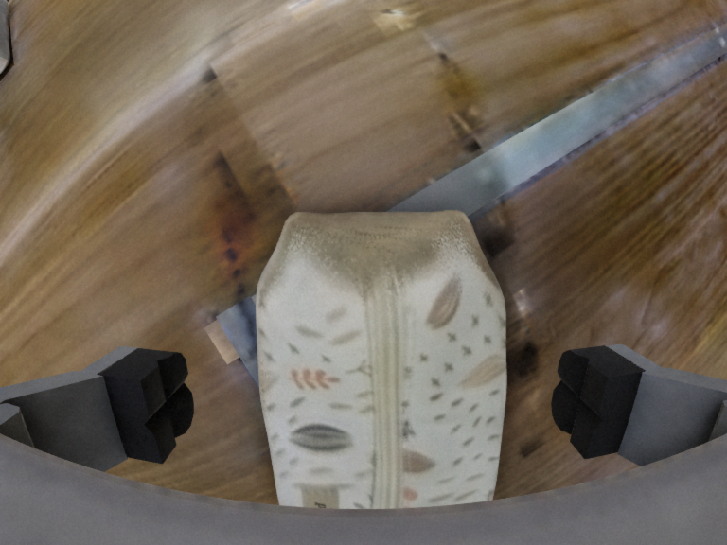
**Question:** Is the arm lined up on the white pouch seen at [360, 395], give or take 5 cm?
**Answer:** Yes

**Question:** how far left-right is the spot at pixel [712, 325] relative to the hand
Answer in cm.
**Answer:** right 18.2

**Question:** How should the jaws travel relative to themselves to get to the spot at pixel [10, 230], in cm?
**Answer:** left 18.1, up 3.4, forward 6.2

**Question:** Is the spot at pixel [520, 406] less than 20 cm from where the fingers end?
**Answer:** Yes

